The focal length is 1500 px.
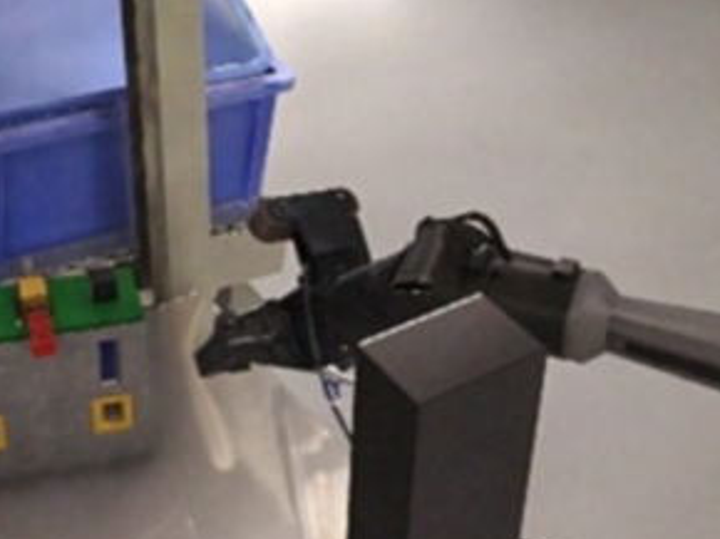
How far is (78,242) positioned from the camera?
1509mm

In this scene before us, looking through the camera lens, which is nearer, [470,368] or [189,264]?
[470,368]

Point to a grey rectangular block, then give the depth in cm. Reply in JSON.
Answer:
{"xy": [85, 413], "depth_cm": 125.1}

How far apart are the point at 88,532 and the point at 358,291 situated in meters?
0.41

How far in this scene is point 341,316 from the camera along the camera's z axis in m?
0.98

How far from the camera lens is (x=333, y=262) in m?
1.01

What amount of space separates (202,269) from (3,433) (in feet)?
1.03

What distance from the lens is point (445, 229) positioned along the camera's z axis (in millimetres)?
882

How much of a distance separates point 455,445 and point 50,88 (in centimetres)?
113.9

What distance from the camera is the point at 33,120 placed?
1.40 meters

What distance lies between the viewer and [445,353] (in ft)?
1.82

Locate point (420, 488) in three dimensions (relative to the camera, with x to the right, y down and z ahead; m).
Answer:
(0.022, 0.080, 0.559)

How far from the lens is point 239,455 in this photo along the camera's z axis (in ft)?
4.32

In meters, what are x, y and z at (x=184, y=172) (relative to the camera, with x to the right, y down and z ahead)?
(-0.164, -0.091, 1.399)

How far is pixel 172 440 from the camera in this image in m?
1.32

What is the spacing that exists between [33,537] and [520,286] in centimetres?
54.0
